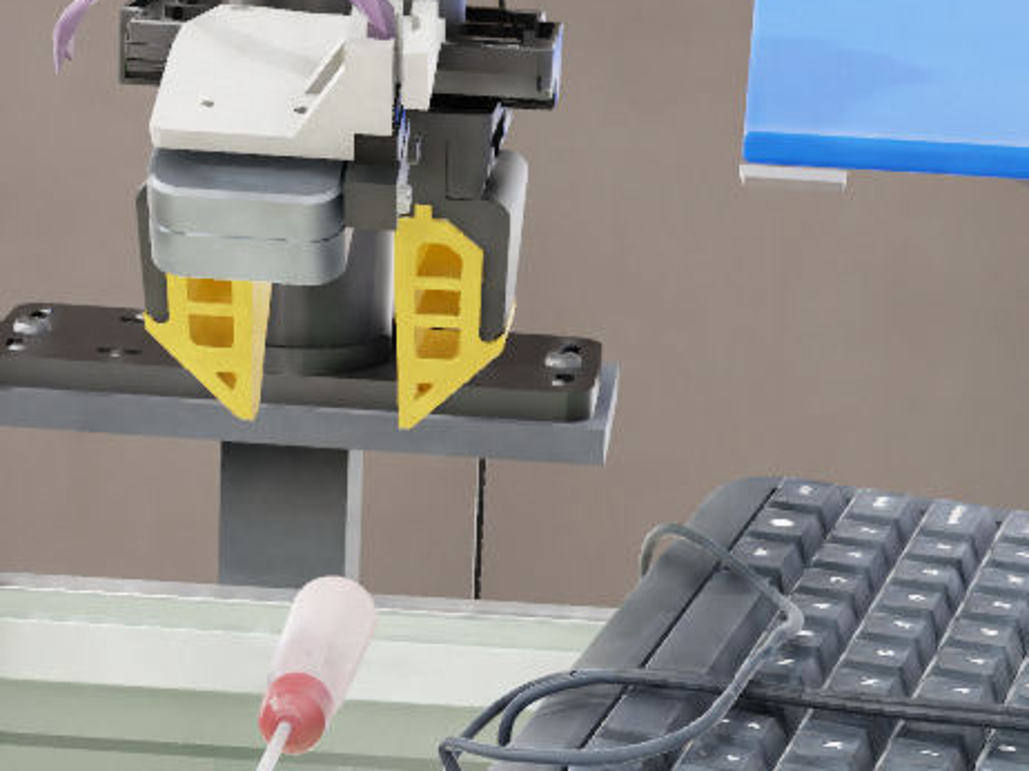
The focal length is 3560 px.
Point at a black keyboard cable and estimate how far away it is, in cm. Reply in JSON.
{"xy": [457, 745], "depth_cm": 70.6}
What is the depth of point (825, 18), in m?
1.28
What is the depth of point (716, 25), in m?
2.48
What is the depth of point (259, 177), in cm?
74.7
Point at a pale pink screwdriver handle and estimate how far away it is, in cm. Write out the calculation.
Position in the image: (332, 656)
Opposite edges: (271, 662), (347, 692)
Size in the image = sqrt((347 - 271)**2 + (692 - 662)**2) = 82 px
Actual size ~ 2.0 cm
Depth = focal length * actual size / size in the image = 3560 * 2.0 / 82 = 86.8 cm
